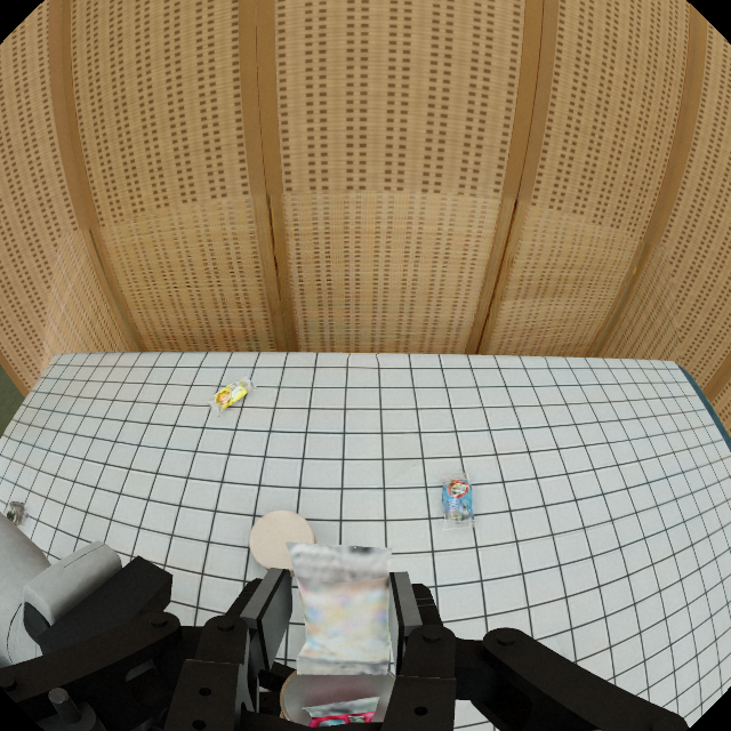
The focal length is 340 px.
Question: How far laterally do the gripper fingers have to travel to be aligned with the yellow wrapped candy at [224, 400], in mm? Reply in plain English.
Answer: With respect to the gripper tips, the lateral displacement of the yellow wrapped candy at [224, 400] is 185 millimetres left.

Question: Which side would I find the blue wrapped candy at [452, 489] on relative to my fingers, left or right? Reply in plain English.
Answer: For alignment with the blue wrapped candy at [452, 489], the direction of travel is right.

Question: How far is the blue wrapped candy at [452, 489] beyond where the jaws currently end, along the gripper axis, in mm? Reply in plain English.
Answer: Projected onto the approach axis, the distance from the fingertips to the blue wrapped candy at [452, 489] comes to 249 millimetres.

Question: How far in front of the end effector tip, along its axis, is the yellow wrapped candy at [224, 400], in mm? Reply in plain English.
Answer: Ignoring sideways offset, the yellow wrapped candy at [224, 400] is ahead of the fingertips along the gripper's pointing direction by 327 millimetres.

